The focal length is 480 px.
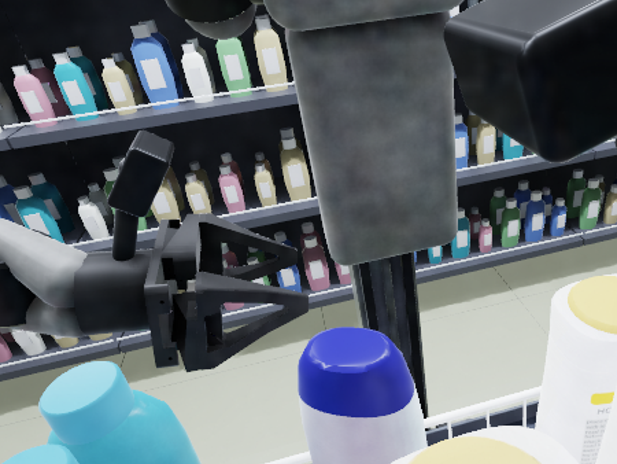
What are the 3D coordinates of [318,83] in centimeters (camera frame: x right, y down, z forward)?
(1.9, -14.8, 48.8)

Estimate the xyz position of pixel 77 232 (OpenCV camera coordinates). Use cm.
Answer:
(-72.5, 0.7, 176.9)

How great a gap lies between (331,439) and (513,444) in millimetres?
146

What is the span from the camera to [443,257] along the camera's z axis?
1.868m

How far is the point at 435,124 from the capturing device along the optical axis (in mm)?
514

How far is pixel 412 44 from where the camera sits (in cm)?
47.5

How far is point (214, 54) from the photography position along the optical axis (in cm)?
168.9

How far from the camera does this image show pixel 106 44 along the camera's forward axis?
1.662m

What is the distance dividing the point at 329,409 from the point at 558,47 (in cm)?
20.4

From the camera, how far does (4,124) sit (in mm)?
1612

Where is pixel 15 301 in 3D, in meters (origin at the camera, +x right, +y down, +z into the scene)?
(-0.186, 0.047, 0.361)

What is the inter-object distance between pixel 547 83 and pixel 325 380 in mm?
185

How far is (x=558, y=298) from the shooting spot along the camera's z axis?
0.199 metres

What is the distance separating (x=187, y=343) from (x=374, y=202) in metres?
0.297

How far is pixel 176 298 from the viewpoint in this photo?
382 mm

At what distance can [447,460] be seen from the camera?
0.111m

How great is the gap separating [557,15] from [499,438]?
10.0 centimetres

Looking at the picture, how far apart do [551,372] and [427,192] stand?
0.365 m
